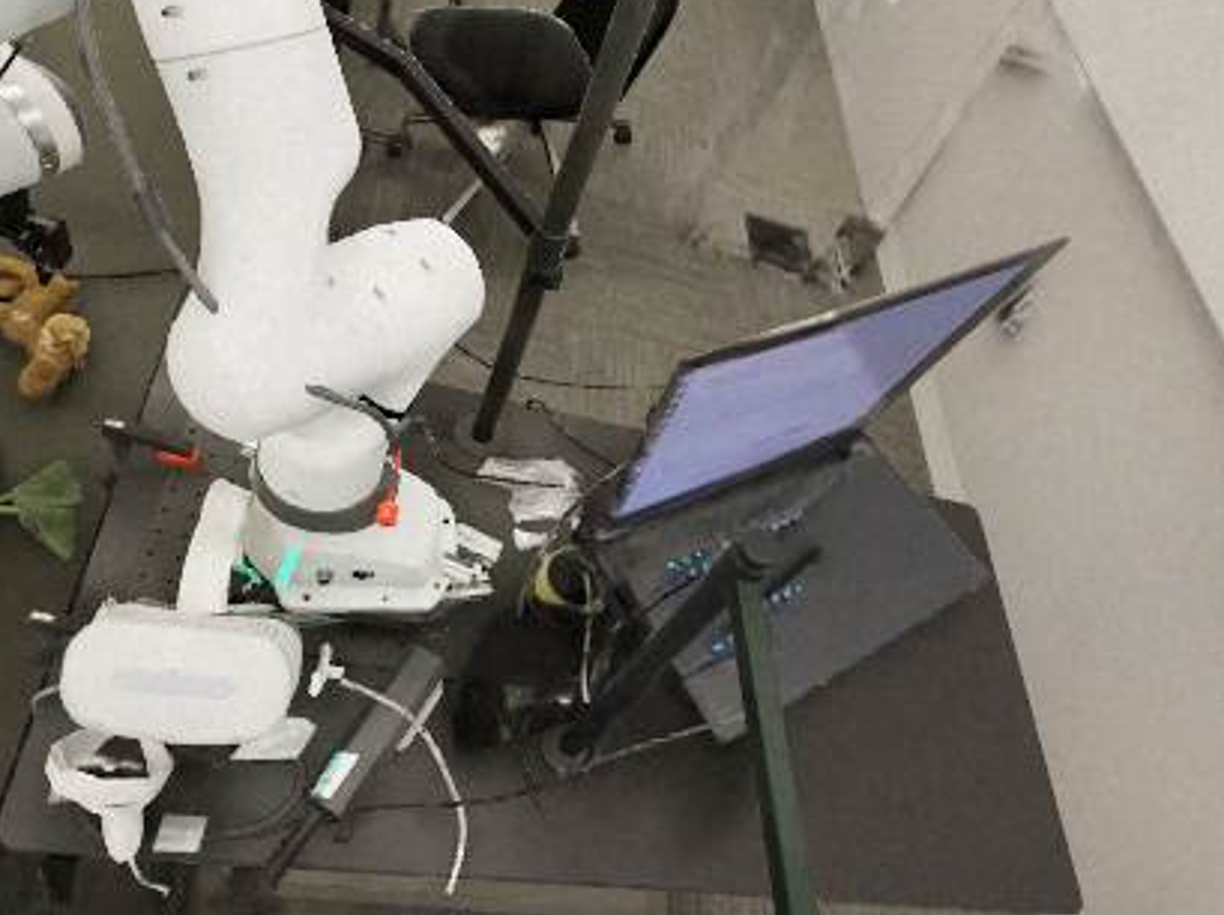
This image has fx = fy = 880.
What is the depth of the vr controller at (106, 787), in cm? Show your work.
True span ~ 8.8 cm
Opposite edges: (48, 763), (145, 804)
Span in the image = sqrt((145 - 48)**2 + (804 - 763)**2) = 105 px
Distance from the camera = focal length * true span / span in the image = 880 * 8.8 / 105 = 73.8 cm
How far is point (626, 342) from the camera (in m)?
2.599
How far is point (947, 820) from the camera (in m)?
1.094
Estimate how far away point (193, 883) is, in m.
1.423
